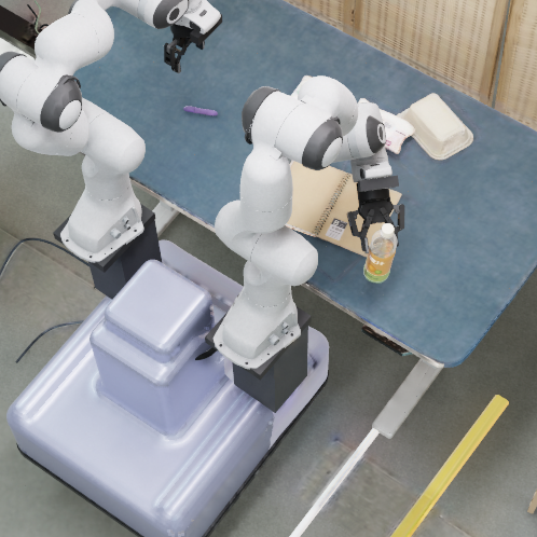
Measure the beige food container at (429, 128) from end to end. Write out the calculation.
True span: about 17.0 cm
Edge pixels: (413, 103), (457, 151)
Apparent span = sqrt((457 - 413)^2 + (151 - 103)^2) = 65 px
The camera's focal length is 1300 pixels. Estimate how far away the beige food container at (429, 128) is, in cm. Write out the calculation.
Depth = focal length * true span / apparent span = 1300 * 17.0 / 65 = 340.0 cm
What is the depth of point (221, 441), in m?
3.437
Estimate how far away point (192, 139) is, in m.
3.463
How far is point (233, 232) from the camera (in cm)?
284.3
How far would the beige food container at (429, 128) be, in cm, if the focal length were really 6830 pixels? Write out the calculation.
Depth = focal length * true span / apparent span = 6830 * 17.0 / 65 = 1786.3 cm
